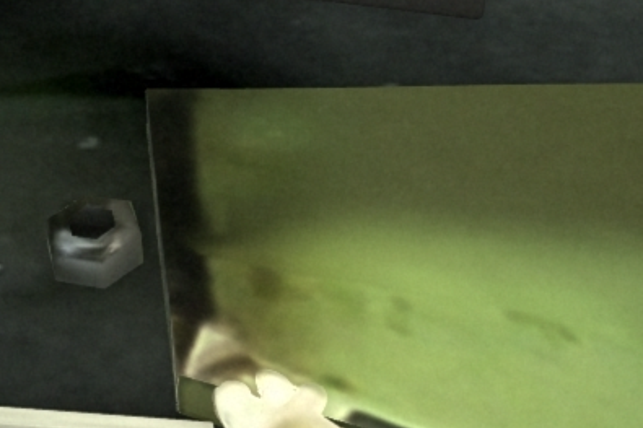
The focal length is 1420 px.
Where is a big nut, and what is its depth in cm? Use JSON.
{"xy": [113, 238], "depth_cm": 66.3}
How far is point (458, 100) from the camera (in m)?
0.730
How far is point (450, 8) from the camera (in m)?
0.839
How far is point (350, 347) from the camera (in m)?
0.598
